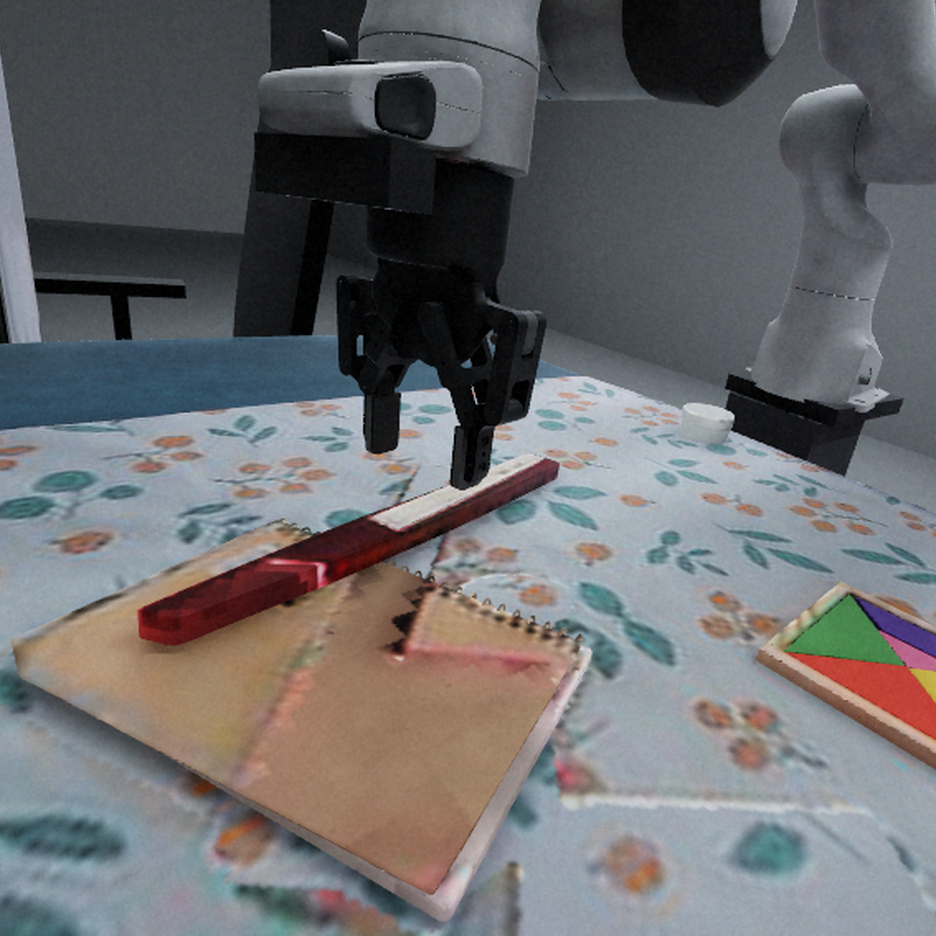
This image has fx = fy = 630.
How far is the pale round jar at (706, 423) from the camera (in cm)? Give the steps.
Physical size ≈ 5.2 cm
Opposite edges: (682, 419), (731, 428)
Apparent size = √((731 − 682)² + (428 − 419)²) = 50 px
Depth = focal length × physical size / apparent size = 630 × 5.2 / 50 = 65.5 cm
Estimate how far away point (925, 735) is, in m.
0.29
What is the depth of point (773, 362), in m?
0.87
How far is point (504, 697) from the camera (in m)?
0.28
